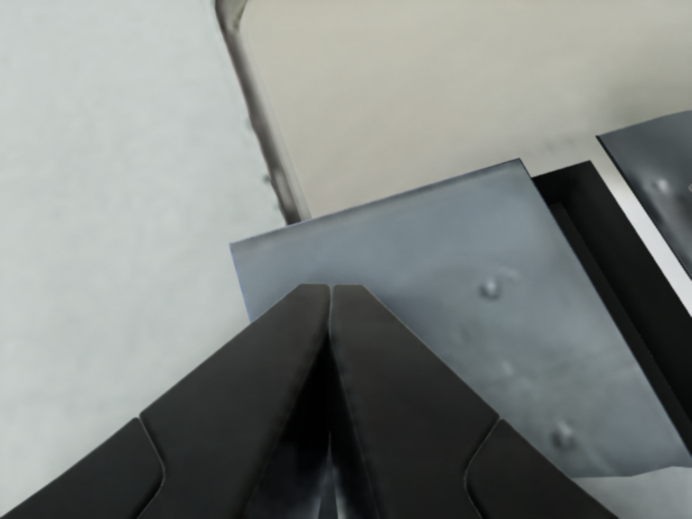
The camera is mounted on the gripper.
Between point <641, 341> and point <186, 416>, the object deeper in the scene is point <641, 341>.
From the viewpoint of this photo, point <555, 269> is 0.083 meters away.
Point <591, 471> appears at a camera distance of 0.071 meters.
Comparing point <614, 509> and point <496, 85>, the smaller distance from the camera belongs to point <614, 509>.
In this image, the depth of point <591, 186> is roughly 0.094 meters.
